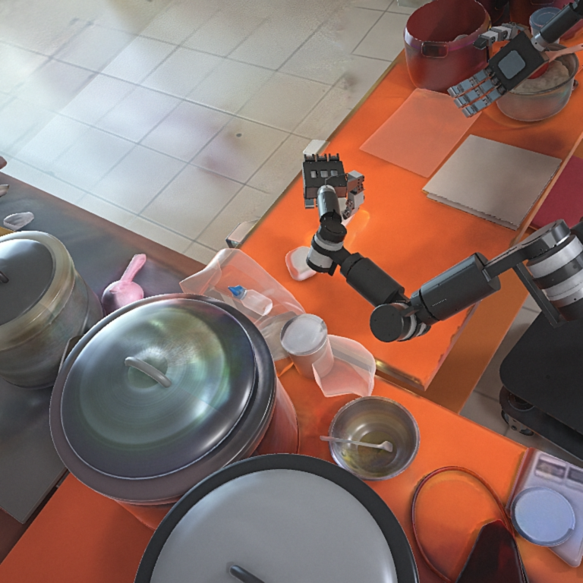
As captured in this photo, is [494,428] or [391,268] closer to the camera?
[391,268]

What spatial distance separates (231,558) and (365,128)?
145.7cm

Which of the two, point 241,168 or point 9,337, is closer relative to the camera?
point 9,337

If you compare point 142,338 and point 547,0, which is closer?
point 142,338

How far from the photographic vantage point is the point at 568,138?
1949 mm

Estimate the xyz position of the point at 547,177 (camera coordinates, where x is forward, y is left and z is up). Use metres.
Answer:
(1.872, -0.701, 0.312)

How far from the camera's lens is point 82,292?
1.82 meters

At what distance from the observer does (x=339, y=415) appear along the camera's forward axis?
155.8 centimetres

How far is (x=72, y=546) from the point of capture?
5.257 ft

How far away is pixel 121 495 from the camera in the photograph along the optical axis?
1.29m

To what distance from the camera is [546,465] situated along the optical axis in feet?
4.69

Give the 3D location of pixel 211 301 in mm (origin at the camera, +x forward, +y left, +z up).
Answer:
(1515, 177, -23)

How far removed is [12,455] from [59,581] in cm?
36.7

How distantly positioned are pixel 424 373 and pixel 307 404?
294 mm

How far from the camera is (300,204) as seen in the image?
2.05 meters

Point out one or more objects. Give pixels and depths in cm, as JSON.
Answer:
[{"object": "large steel pot", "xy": [152, 503], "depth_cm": 130.0}, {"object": "steel pot lid", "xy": [161, 400], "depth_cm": 133.4}, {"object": "translucent plastic sheet", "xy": [439, 119], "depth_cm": 209.7}]

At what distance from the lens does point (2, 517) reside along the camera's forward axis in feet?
5.87

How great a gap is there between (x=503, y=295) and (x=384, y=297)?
3.105 ft
